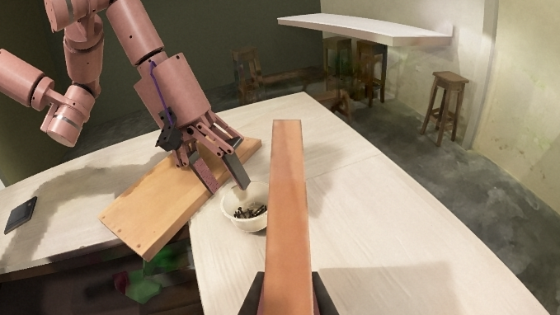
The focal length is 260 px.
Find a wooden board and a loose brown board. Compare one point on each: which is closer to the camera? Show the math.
Wooden board: pixel (294, 229), depth ~ 11.2 cm
Loose brown board: pixel (133, 215), depth ~ 42.4 cm
Comparison: 11.2 < 42.4
Closer: wooden board
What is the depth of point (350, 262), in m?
0.34
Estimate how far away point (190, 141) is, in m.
0.33
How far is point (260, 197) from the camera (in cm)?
44.7
